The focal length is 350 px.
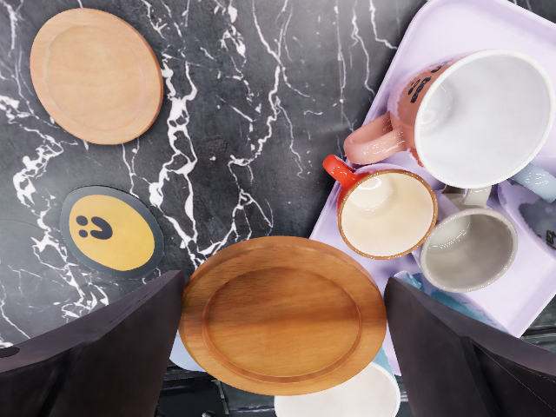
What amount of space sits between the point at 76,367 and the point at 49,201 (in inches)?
10.40

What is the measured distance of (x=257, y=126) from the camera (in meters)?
0.27

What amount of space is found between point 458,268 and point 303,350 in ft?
0.57

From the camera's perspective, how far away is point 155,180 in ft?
0.93

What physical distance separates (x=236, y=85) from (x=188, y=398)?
30.7cm

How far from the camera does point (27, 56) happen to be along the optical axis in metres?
0.25

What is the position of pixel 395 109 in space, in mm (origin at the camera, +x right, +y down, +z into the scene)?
(71, -60, 213)

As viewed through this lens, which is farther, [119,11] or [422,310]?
[119,11]

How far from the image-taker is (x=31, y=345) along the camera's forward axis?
0.08m

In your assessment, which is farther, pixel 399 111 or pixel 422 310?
pixel 399 111

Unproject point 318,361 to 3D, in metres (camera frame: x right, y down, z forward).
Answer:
(0.019, 0.072, 0.165)

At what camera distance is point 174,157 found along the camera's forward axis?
0.28 m

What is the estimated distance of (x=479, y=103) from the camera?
227mm

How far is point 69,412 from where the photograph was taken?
2.88 inches

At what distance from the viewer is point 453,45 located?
0.798ft

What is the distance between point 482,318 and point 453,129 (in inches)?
5.16

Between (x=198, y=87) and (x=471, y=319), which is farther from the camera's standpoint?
(x=198, y=87)

